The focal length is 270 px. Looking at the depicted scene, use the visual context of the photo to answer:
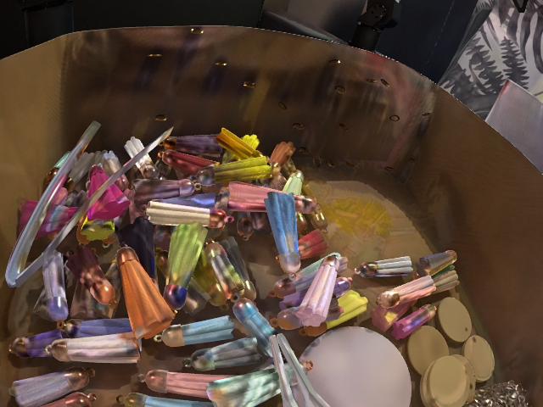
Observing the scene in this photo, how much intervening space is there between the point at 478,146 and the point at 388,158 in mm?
74

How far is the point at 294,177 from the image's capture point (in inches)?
5.33

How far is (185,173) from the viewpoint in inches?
5.21

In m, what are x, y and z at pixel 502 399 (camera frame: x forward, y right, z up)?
(0.069, 0.105, -0.089)

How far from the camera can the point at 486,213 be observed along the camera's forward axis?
5.22 inches

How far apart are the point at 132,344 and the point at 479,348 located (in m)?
0.158

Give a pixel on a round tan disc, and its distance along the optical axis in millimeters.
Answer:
(422, 352), 96 millimeters

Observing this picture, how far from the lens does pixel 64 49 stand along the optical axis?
9.5 centimetres

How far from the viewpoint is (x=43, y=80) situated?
0.089 metres

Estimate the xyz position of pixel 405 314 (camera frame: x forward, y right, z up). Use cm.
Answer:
(11.3, 6.4, -5.3)

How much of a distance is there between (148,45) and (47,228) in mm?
106

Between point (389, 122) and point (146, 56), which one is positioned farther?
point (389, 122)

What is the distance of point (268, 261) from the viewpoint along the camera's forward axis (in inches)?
4.66

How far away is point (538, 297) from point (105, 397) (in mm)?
203

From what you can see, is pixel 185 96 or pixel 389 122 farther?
pixel 389 122

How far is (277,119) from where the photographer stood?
162 mm

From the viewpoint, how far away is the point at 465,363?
0.306 ft

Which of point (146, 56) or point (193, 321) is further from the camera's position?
point (146, 56)
